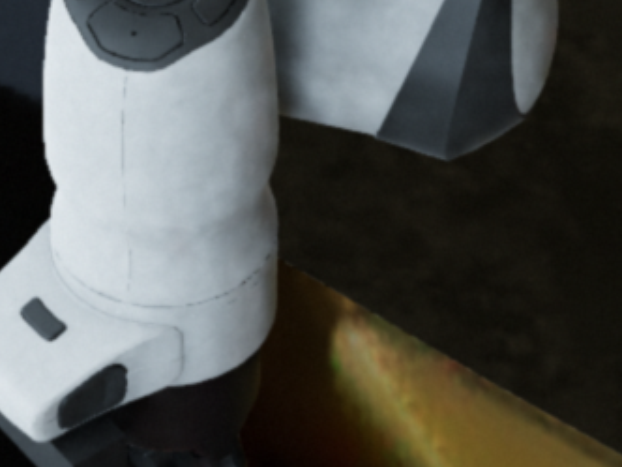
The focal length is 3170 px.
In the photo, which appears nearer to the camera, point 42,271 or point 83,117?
point 83,117

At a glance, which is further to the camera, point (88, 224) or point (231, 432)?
point (231, 432)

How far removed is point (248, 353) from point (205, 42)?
0.537ft

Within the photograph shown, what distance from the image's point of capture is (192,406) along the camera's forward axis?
125.1 cm

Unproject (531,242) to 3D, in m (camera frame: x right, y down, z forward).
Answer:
(0.158, 0.007, 2.280)

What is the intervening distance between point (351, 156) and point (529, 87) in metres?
1.130

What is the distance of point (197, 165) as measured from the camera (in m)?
1.148

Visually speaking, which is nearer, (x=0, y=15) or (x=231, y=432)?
(x=231, y=432)

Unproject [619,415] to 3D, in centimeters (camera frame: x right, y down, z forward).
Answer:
(21.0, 12.4, 216.3)

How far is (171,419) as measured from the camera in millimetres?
1254

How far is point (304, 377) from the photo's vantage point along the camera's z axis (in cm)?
174.0

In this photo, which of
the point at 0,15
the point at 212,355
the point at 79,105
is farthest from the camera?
the point at 0,15

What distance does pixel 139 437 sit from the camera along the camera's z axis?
1.265m

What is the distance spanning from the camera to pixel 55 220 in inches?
47.81

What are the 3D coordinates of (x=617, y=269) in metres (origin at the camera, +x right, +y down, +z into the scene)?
(0.218, 0.025, 2.262)

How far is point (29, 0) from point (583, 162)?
80.9cm

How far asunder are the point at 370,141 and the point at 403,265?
130mm

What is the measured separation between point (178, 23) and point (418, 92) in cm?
11.2

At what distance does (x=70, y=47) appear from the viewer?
113.3 cm

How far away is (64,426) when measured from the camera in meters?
1.207

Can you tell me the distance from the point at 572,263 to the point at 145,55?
3.849ft

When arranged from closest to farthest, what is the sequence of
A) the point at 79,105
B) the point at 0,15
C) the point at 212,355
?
the point at 79,105
the point at 212,355
the point at 0,15

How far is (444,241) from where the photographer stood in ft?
7.480
